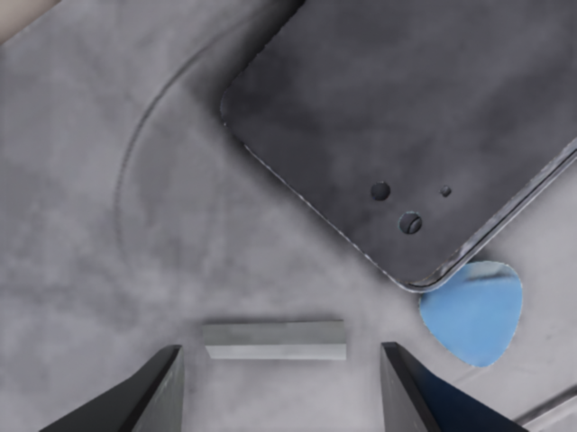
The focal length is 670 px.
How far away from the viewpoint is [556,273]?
0.659ft

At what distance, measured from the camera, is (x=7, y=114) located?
18.3cm

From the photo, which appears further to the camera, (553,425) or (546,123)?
(553,425)

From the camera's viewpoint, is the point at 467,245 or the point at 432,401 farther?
the point at 467,245

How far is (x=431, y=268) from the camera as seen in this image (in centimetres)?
18.8

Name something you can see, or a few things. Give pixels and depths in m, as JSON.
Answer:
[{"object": "light grey strip", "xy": [223, 346], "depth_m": 0.199}, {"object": "blue plastic pick", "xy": [479, 324], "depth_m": 0.202}]

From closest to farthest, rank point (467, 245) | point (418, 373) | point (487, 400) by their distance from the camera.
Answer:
point (418, 373) → point (467, 245) → point (487, 400)

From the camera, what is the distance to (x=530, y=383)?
21.1 centimetres

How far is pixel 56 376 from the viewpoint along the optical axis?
206 mm

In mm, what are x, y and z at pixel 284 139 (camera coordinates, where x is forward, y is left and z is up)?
(177, 1, 20)

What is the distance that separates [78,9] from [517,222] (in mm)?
136

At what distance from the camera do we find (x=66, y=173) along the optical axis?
0.616 feet

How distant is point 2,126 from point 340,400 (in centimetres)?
12.9

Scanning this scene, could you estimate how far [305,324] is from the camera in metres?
0.20

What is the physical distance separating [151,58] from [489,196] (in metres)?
0.10

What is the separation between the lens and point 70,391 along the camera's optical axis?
0.679ft

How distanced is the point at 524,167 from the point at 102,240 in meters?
0.12

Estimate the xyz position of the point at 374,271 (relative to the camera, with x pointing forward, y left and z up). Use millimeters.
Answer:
(199, -26, -16)
